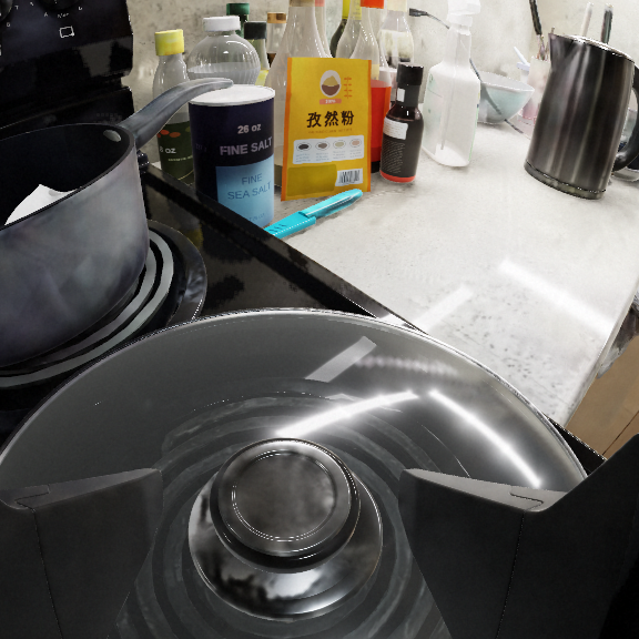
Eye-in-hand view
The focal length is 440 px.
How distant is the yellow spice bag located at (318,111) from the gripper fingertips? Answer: approx. 17.2 inches
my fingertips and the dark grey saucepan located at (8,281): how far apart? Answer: approx. 6.5 inches
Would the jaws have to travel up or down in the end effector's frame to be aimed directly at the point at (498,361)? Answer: up
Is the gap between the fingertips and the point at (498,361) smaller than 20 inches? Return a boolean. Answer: true
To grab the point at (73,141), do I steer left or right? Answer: left
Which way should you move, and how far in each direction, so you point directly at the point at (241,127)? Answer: left 1.5 inches, up 8.7 inches
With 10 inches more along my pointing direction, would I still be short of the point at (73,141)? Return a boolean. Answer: false
